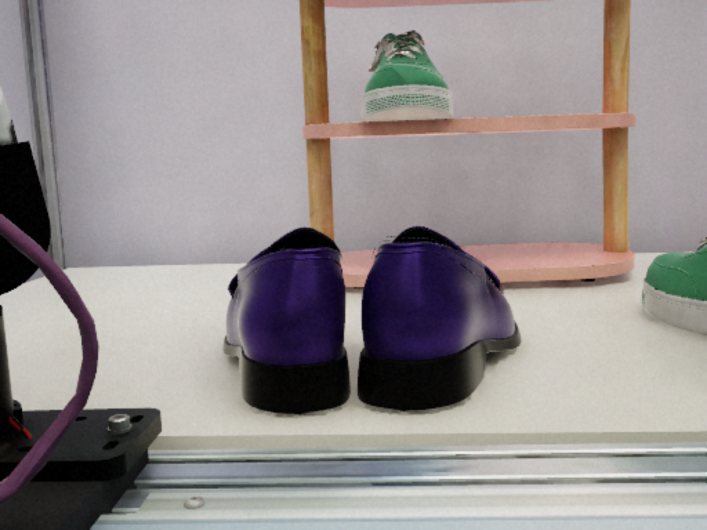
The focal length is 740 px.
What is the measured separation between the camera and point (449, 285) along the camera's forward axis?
1.496ft

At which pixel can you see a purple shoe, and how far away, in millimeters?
(428, 355), 449 millimeters

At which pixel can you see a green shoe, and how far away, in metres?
(405,87), 0.720 metres

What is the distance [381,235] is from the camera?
1.135 metres

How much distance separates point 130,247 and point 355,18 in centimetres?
49.5

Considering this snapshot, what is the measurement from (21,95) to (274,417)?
0.840 metres

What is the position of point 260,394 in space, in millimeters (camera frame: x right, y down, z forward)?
(-58, 80, 457)

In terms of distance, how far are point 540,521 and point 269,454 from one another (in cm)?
15.2

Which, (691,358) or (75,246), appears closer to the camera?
(691,358)

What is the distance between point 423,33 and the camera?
108.7cm

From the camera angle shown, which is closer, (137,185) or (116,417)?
(116,417)

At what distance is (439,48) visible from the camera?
1089mm

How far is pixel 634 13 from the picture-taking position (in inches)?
41.96

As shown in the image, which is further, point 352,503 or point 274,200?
point 274,200

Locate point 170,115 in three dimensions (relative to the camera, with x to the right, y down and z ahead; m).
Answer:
(-0.280, -0.229, 1.126)

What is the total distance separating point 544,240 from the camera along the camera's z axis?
112.2 centimetres

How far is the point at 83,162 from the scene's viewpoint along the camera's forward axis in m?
1.144

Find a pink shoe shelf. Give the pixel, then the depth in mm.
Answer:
(582, 265), 831 mm

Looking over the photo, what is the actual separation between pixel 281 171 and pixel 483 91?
0.328m

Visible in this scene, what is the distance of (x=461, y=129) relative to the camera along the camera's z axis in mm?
811
